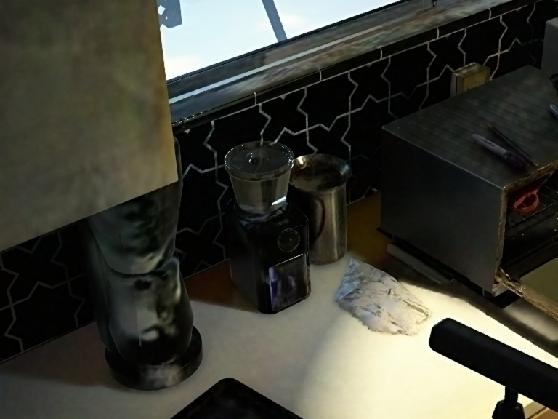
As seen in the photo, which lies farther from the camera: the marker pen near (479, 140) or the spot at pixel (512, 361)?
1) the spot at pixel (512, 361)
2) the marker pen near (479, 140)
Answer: 2
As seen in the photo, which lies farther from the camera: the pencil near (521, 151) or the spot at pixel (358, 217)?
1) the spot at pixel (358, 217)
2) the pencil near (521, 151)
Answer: 1
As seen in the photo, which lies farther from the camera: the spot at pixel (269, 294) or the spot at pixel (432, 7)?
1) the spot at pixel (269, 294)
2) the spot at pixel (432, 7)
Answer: 2
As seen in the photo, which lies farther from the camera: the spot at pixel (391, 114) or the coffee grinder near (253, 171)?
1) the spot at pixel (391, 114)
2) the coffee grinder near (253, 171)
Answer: 1
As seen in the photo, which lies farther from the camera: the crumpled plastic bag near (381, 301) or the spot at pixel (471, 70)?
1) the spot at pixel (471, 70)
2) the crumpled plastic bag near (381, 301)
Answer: 1
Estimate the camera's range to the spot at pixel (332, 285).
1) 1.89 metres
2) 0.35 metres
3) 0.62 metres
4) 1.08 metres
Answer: 1
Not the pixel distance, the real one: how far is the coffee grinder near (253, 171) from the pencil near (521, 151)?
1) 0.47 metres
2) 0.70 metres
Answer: 1
